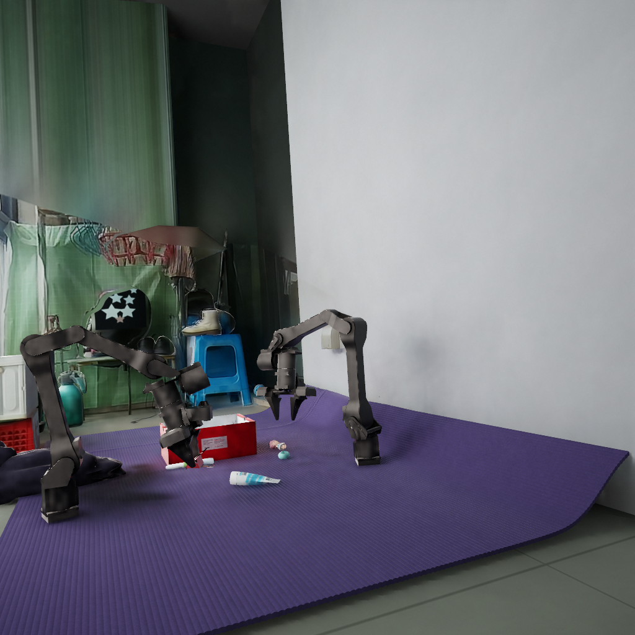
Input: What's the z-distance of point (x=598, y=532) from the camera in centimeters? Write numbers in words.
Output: eighty-nine centimetres
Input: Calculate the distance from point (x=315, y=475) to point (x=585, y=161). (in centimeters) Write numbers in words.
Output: ninety-six centimetres
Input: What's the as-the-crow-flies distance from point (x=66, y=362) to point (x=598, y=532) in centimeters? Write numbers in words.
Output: two hundred sixty-eight centimetres
